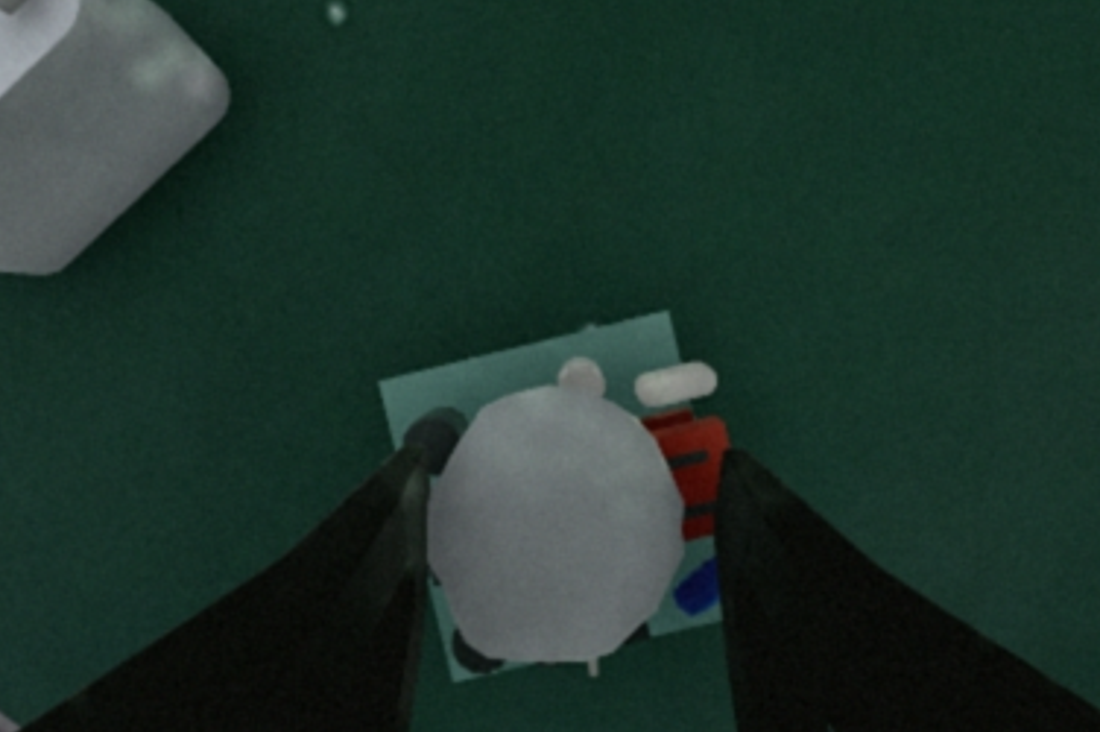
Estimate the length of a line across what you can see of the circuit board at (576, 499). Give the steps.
True span ~ 4.3 cm
Endpoints: (538, 343), (614, 649)
Apparent span = sqrt((614 - 538)**2 + (649 - 343)**2) = 315 px
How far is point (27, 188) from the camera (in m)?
0.133
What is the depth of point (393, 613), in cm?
10.2
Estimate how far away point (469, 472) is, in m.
0.111
